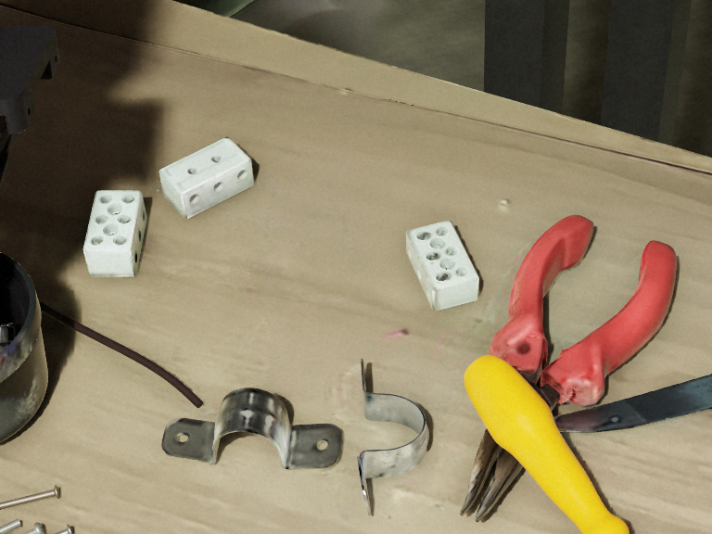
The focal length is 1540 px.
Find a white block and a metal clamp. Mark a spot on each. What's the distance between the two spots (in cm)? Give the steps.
White block: pixel (221, 162), depth ≈ 69.6 cm
Metal clamp: pixel (239, 403), depth ≈ 59.0 cm
Difference across the image ≈ 10.1 cm
Depth difference = 69.6 - 59.0 = 10.6 cm
Distance = sqrt(difference across the image^2 + depth difference^2) = sqrt(10.1^2 + 10.6^2) = 14.6 cm
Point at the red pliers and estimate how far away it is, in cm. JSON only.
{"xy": [616, 336], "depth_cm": 61.1}
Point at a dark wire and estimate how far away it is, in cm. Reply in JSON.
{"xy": [135, 358], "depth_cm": 63.1}
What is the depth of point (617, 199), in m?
0.692
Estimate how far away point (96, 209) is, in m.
0.678
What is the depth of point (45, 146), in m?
0.736
